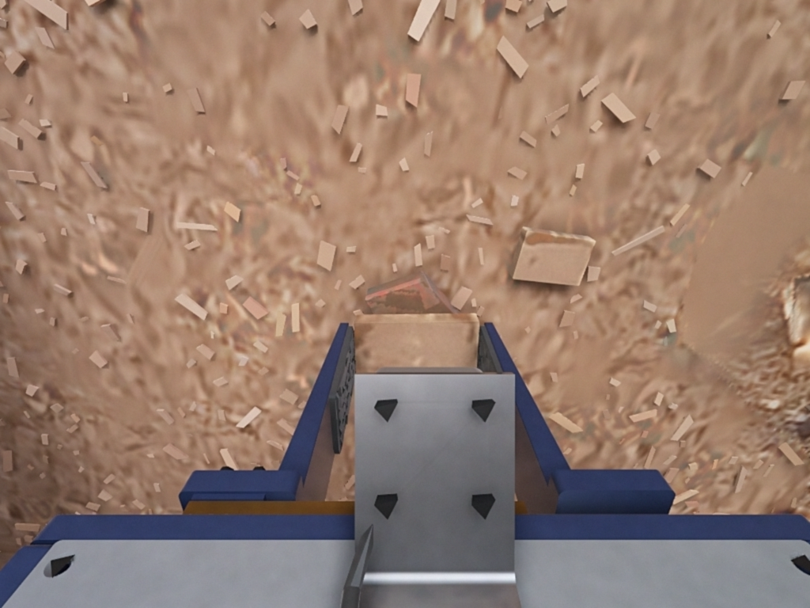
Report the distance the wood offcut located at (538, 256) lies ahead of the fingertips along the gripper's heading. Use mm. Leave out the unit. 23
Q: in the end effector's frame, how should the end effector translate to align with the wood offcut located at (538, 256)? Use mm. 57 right, 36 up
